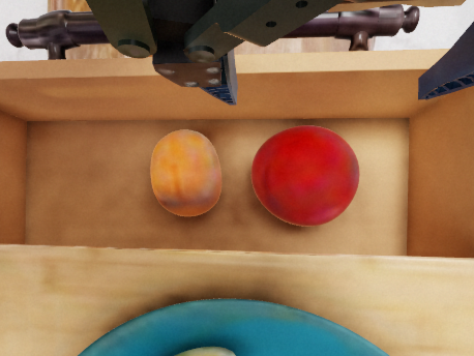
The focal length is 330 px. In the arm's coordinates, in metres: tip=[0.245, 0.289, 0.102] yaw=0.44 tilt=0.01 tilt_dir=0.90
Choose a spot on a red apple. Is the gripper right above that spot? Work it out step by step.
Red apple: at (320, 187)
Where the gripper would land: (299, 130)
Error right in the image ~ 0.014 m
Error up in the image ~ -0.044 m
Image right, in the arm's axes = (cos(yaw), sin(yaw)) = (cos(0.44), sin(0.44)) = (0.905, 0.426)
Image up, in the arm's axes = (-sin(yaw), cos(yaw)) = (-0.426, 0.905)
Move = error right * image right + error up * image up = 0.014 * (0.905, 0.426) + (-0.044) * (-0.426, 0.905) = (0.031, -0.034) m
Target = tip + move = (0.245, 0.289) + (0.031, -0.034) = (0.276, 0.255) m
Length of the move = sqrt(0.031**2 + (-0.034)**2) = 0.046 m
Lined up (within 0.02 m)? 0.046 >= 0.02, so no
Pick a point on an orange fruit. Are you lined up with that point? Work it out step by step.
Orange fruit: at (173, 174)
Where the gripper would land: (299, 130)
Error right in the image ~ -0.097 m
Error up in the image ~ -0.034 m
Image right, in the arm's axes = (cos(yaw), sin(yaw)) = (cos(0.44), sin(0.44)) = (0.905, 0.426)
Image up, in the arm's axes = (-sin(yaw), cos(yaw)) = (-0.426, 0.905)
Move = error right * image right + error up * image up = -0.097 * (0.905, 0.426) + (-0.034) * (-0.426, 0.905) = (-0.073, -0.072) m
Target = tip + move = (0.245, 0.289) + (-0.073, -0.072) = (0.172, 0.217) m
Length of the move = sqrt((-0.073)**2 + (-0.072)**2) = 0.103 m
Lined up (within 0.02 m)? 0.103 >= 0.02, so no
